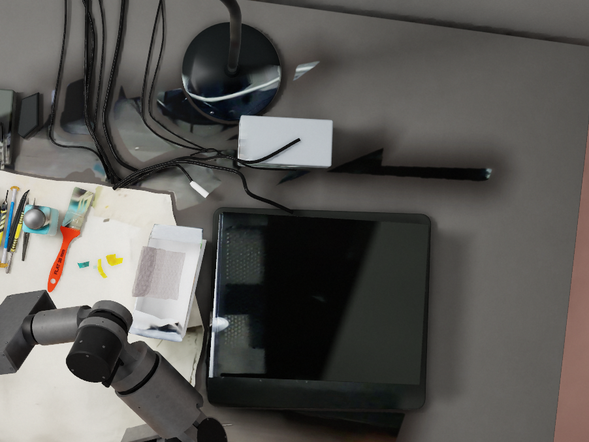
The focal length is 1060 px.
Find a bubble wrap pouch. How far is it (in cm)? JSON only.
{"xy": [149, 273], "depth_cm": 185.7}
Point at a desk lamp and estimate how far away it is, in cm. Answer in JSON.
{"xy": [246, 59], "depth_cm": 197.9}
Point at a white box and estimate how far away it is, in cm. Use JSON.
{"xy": [267, 140], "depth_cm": 190.5}
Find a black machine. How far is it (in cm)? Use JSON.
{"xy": [350, 291], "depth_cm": 193.8}
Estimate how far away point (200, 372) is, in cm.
201.1
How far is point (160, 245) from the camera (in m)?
1.992
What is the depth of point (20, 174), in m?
1.967
